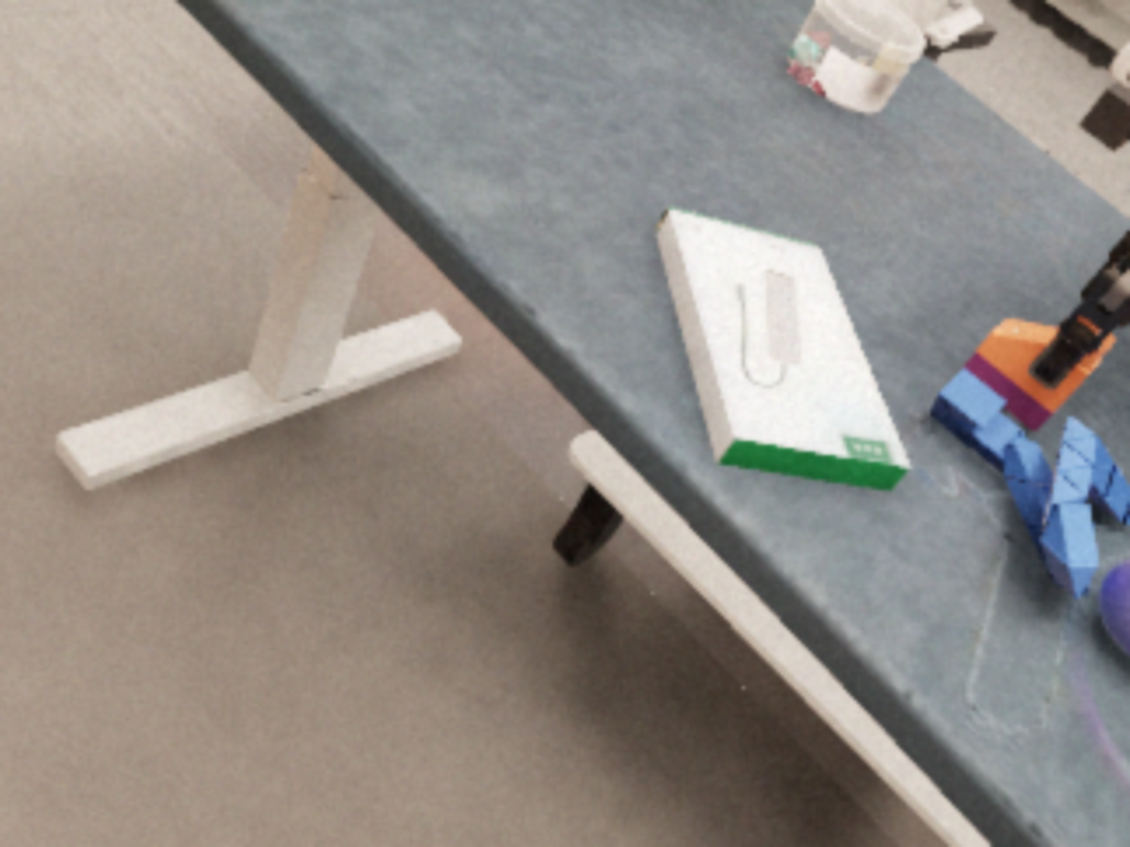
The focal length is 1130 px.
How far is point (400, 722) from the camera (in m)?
1.233
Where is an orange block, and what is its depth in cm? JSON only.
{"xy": [1026, 337], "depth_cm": 73.0}
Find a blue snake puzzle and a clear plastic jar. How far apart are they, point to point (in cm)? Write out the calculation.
Blue snake puzzle: at (1058, 516), depth ~ 58.4 cm
Clear plastic jar: at (841, 61), depth ~ 96.1 cm
Gap in the image plane ~ 35.0 cm
Depth gap = 96.1 - 58.4 = 37.7 cm
Distance = sqrt(gap in the image plane**2 + depth gap**2) = sqrt(35.0**2 + 37.7**2) = 51.4 cm
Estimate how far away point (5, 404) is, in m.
1.301
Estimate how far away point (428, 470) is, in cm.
149.6
